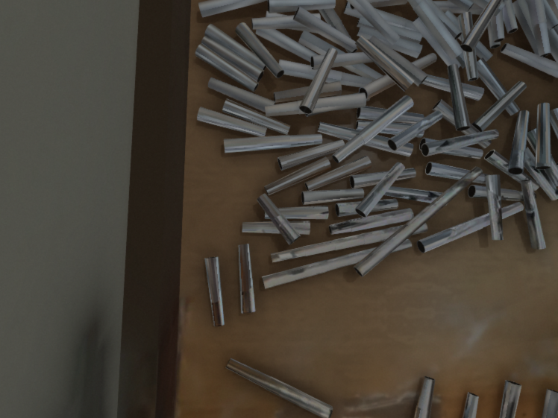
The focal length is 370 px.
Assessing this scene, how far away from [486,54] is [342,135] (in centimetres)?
11.3

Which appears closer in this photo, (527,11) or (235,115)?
(235,115)

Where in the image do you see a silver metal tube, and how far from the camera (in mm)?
(373,220), 220 mm

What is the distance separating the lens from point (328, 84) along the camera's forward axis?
0.228 m

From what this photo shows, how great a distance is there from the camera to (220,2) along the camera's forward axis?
8.91 inches

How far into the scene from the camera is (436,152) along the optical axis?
222mm

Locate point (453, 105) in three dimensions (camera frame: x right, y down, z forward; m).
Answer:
(0.110, -0.065, 0.229)

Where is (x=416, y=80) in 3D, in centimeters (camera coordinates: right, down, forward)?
(8.4, -7.8, 22.2)

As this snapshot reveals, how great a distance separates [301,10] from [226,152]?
0.308 feet

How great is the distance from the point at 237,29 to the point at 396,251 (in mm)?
168

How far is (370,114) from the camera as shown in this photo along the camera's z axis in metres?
0.229

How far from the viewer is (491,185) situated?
222 millimetres

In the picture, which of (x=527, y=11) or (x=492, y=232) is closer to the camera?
(x=492, y=232)

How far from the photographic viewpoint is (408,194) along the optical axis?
0.225m

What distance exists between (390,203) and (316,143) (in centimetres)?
5.9

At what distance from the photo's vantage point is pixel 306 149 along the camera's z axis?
22.5 cm

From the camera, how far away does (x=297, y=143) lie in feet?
0.735
